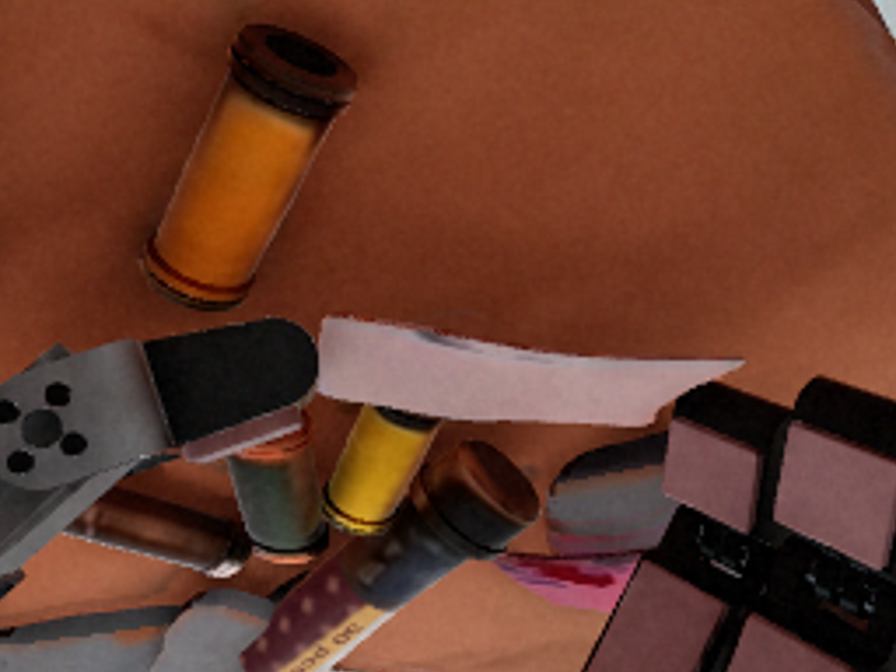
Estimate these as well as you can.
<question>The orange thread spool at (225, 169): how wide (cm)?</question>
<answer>Maybe 1.9 cm.</answer>
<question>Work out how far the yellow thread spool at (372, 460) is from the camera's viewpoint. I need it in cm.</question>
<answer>25.5 cm or so.</answer>
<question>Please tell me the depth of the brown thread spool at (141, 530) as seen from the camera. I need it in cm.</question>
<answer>I'd estimate 26.0 cm.</answer>
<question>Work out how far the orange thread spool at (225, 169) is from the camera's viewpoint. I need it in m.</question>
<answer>0.177 m, roughly.</answer>
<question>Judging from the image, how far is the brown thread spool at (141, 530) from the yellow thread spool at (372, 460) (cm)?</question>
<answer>About 6.1 cm, straight-line.</answer>
